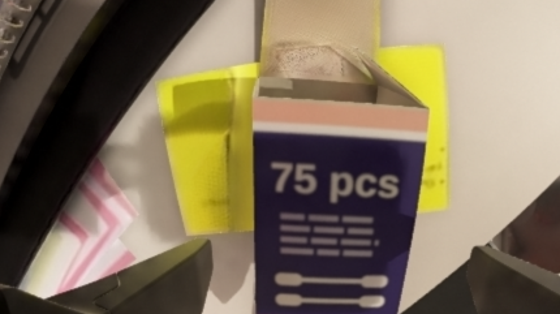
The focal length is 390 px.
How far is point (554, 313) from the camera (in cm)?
6.8
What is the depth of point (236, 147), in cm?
17.3
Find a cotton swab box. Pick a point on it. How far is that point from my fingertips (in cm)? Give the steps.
Where the fingertips would meet: at (344, 262), depth: about 11.0 cm
Cotton swab box: at (330, 246), depth: about 12.9 cm
Ahead = object depth - fingertip depth = 12.9 - 11.0 = 1.9 cm
Right of the fingertips: about -0.3 cm
Down from the fingertips: about -0.1 cm
Distance = sqrt(ahead^2 + right^2 + down^2) = sqrt(1.9^2 + (-0.3)^2 + (-0.1)^2) = 1.9 cm
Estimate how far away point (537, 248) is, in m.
0.91
